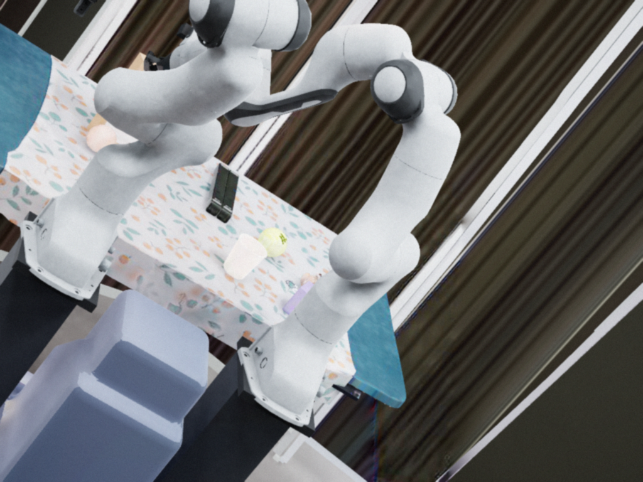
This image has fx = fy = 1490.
A straight line from the yellow green tennis ball at (275, 236) to the pale peach ball at (106, 135) would be 0.5 m long.
The camera sees the pale peach ball at (106, 135) at a depth of 3.3 m.
Measured point to point, the black folded stand at (222, 209) and the white cup at (246, 246) are 0.2 m apart.
In this image, the depth of the yellow green tennis ball at (275, 236) is roughly 3.5 m.
Measured in 3D, the distance from the surface at (223, 216) to the surface at (216, 327) is 0.4 m.
Taking depth into account, the surface at (265, 441) and the surface at (311, 381) are 0.2 m apart.
A straight line from the surface at (232, 60) to the surface at (53, 181) would be 0.7 m long.
When the surface at (265, 441) and the black folded stand at (222, 209) are compared by distance to the camera, the closer is the surface at (265, 441).
